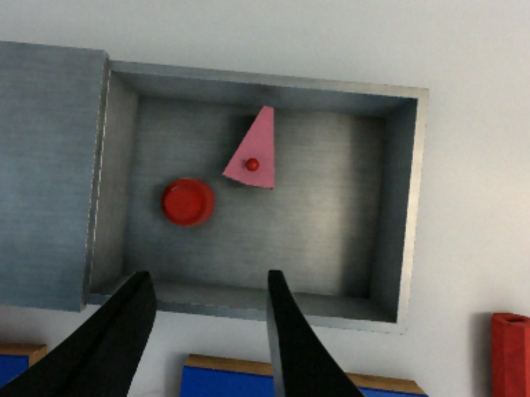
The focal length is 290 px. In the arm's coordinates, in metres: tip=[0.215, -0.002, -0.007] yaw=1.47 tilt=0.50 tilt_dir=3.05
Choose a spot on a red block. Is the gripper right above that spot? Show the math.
Red block: pixel (525, 338)
Where the gripper would land: (229, 251)
Offset right in the picture ~ 0.186 m
Offset up in the picture ~ -0.052 m
Picture right, in the arm's axes = (cos(yaw), sin(yaw)) = (cos(1.47), sin(1.47)) = (0.101, 0.995)
Picture up, in the arm's axes = (-sin(yaw), cos(yaw)) = (-0.995, 0.101)
Move = offset right * picture right + offset up * picture up = 0.186 * (0.101, 0.995) + (-0.052) * (-0.995, 0.101) = (0.071, 0.180) m
Goal = tip + move = (0.215, -0.002) + (0.071, 0.180) = (0.286, 0.178) m
Distance to move = sqrt(0.071**2 + 0.180**2) = 0.193 m
Lined up (within 0.02 m)? 0.193 >= 0.02, so no
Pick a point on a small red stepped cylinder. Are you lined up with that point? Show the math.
Small red stepped cylinder: pixel (192, 193)
Where the gripper would land: (229, 251)
Offset right in the picture ~ -0.019 m
Offset up in the picture ~ 0.039 m
Picture right, in the arm's axes = (cos(yaw), sin(yaw)) = (cos(1.47), sin(1.47)) = (0.101, 0.995)
Picture up, in the arm's axes = (-sin(yaw), cos(yaw)) = (-0.995, 0.101)
Move = offset right * picture right + offset up * picture up = -0.019 * (0.101, 0.995) + 0.039 * (-0.995, 0.101) = (-0.041, -0.015) m
Goal = tip + move = (0.215, -0.002) + (-0.041, -0.015) = (0.174, -0.017) m
Distance to move = sqrt((-0.041)**2 + (-0.015)**2) = 0.044 m
Lined up (within 0.02 m)? 0.044 >= 0.02, so no
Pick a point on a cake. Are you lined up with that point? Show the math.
Cake: pixel (254, 146)
Where the gripper would land: (229, 251)
Offset right in the picture ~ 0.018 m
Offset up in the picture ~ 0.066 m
Picture right, in the arm's axes = (cos(yaw), sin(yaw)) = (cos(1.47), sin(1.47)) = (0.101, 0.995)
Picture up, in the arm's axes = (-sin(yaw), cos(yaw)) = (-0.995, 0.101)
Move = offset right * picture right + offset up * picture up = 0.018 * (0.101, 0.995) + 0.066 * (-0.995, 0.101) = (-0.064, 0.025) m
Goal = tip + move = (0.215, -0.002) + (-0.064, 0.025) = (0.151, 0.023) m
Distance to move = sqrt((-0.064)**2 + 0.025**2) = 0.069 m
Lined up (within 0.02 m)? 0.069 >= 0.02, so no
